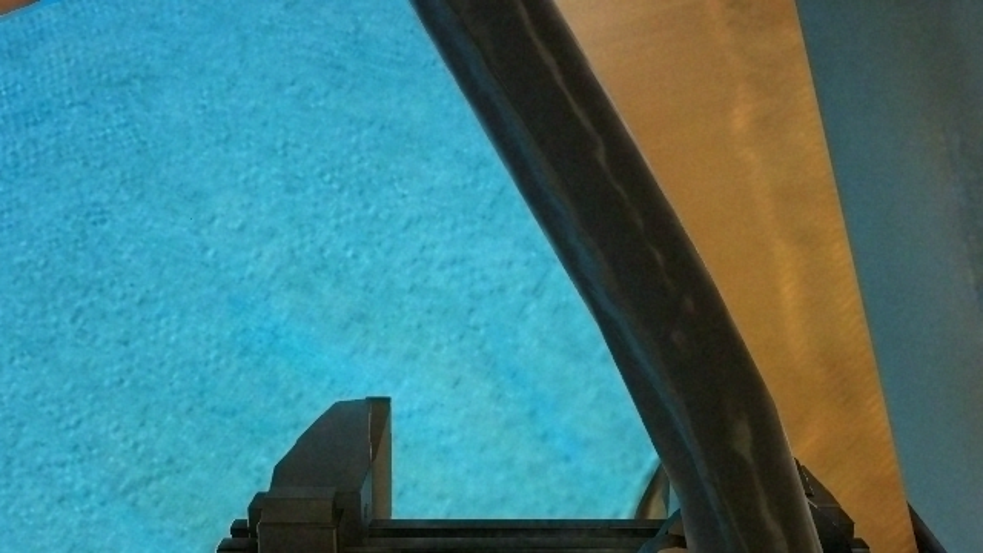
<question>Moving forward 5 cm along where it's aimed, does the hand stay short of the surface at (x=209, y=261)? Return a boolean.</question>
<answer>True</answer>
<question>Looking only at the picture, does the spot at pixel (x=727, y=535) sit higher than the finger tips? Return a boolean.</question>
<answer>False</answer>
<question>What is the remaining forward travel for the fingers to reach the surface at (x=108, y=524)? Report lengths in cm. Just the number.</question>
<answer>9.4</answer>
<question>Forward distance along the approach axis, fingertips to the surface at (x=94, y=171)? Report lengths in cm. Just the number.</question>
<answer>10.8</answer>
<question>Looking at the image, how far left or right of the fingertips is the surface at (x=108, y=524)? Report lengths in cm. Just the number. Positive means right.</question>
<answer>-13.5</answer>
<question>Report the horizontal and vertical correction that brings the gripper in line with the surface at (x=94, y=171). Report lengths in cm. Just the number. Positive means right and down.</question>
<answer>(-13.6, -5.0)</answer>
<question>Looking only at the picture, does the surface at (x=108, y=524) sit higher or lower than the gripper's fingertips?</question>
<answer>Lower</answer>
